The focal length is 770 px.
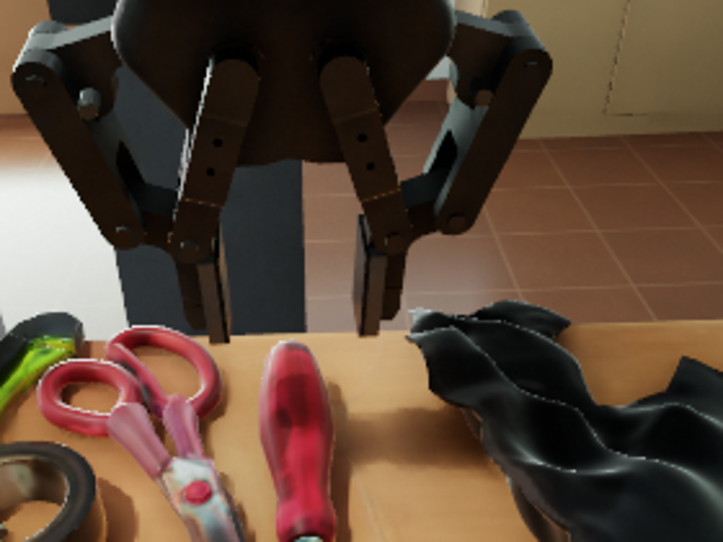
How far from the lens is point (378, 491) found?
0.286m

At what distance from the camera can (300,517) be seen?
0.250 m

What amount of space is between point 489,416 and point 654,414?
0.074 metres

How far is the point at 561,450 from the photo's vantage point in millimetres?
264

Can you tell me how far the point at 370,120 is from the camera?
0.653 ft

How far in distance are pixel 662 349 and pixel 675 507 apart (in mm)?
153

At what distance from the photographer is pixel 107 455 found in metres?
0.299

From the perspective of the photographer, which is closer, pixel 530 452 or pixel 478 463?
pixel 530 452

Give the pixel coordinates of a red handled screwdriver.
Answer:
(308, 442)

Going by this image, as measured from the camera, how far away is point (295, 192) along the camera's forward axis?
1.800ft

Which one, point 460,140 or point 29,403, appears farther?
point 29,403

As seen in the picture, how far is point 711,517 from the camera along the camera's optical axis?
0.228 meters

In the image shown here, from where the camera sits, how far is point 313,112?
0.202 meters

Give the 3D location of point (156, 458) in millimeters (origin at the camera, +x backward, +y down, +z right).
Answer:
(-282, 70, -77)

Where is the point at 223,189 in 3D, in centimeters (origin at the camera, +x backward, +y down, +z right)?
(-20.7, -2.2, -3.7)

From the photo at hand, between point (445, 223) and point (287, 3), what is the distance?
0.079m

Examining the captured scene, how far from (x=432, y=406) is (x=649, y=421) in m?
0.087

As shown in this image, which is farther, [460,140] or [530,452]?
[530,452]
